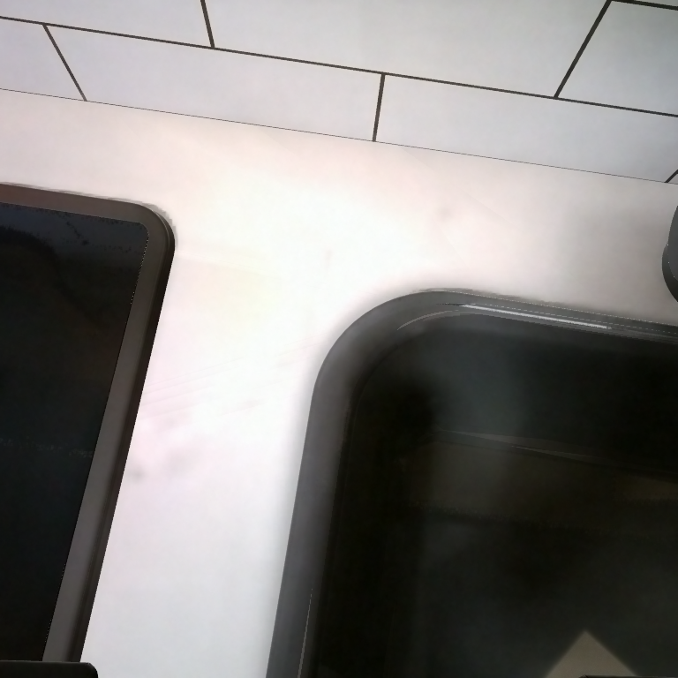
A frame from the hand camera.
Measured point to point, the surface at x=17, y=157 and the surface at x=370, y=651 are 20.6 centimeters apart.
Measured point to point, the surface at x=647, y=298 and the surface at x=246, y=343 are 12.7 centimeters apart.
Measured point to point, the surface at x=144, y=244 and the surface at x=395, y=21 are 9.8 centimeters apart.
